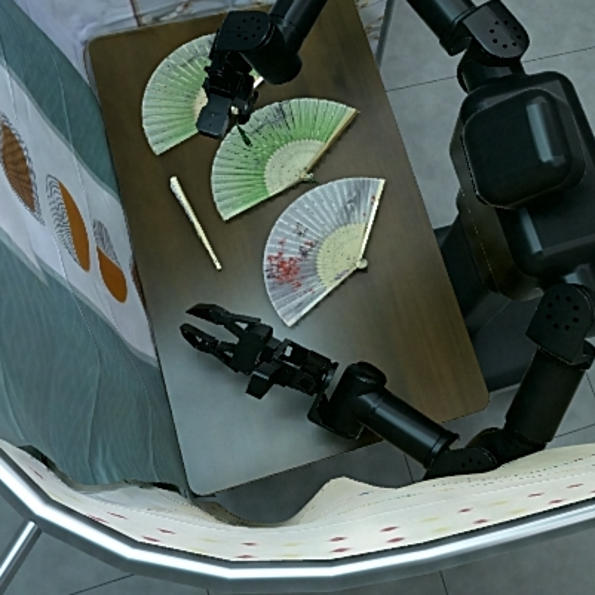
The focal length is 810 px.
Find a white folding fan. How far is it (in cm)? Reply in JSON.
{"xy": [301, 270], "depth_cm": 162.6}
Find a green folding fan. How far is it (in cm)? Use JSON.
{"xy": [300, 144], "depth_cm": 170.9}
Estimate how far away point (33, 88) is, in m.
1.264
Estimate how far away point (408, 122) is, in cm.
261.8
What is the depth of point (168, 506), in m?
1.101
